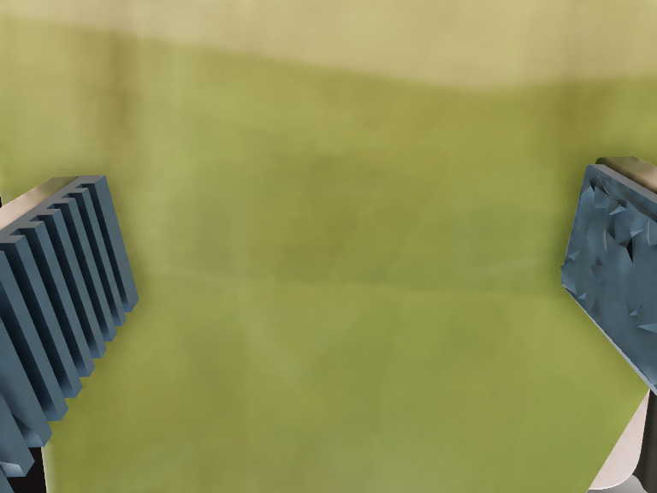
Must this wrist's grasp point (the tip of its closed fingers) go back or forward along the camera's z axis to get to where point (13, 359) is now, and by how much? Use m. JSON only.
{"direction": "back", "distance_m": 0.027}

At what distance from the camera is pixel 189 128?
9.0cm

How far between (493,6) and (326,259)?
57 millimetres

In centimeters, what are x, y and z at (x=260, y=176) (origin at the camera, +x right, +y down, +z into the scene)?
(-1.4, -1.4, 9.1)

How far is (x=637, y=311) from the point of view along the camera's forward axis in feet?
0.200

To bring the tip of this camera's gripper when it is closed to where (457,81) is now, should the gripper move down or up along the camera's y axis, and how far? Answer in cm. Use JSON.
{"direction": "up", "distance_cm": 2.9}

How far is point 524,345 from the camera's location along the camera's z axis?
9.6cm

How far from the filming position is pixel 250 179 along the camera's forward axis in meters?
0.091

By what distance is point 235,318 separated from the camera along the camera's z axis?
0.319 feet

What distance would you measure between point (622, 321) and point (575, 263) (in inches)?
0.57

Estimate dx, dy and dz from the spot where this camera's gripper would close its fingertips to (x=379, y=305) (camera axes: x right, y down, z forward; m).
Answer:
(0.008, 0.014, 0.017)

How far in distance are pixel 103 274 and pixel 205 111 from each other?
0.121 ft

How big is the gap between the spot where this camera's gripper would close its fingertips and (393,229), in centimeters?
1.8

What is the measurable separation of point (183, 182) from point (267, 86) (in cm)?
2.5

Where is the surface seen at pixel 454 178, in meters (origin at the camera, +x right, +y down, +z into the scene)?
(0.025, -0.013, 0.090)

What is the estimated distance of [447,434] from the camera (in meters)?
0.100

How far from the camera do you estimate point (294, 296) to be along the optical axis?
0.096 metres

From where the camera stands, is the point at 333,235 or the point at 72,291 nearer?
the point at 72,291

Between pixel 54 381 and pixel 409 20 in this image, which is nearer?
pixel 54 381

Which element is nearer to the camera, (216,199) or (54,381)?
(54,381)

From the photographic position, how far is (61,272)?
0.061 meters

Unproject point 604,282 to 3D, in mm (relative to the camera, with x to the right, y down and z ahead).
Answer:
(41, 5, 69)

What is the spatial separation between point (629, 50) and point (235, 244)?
8.3 cm

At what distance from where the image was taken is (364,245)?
93mm
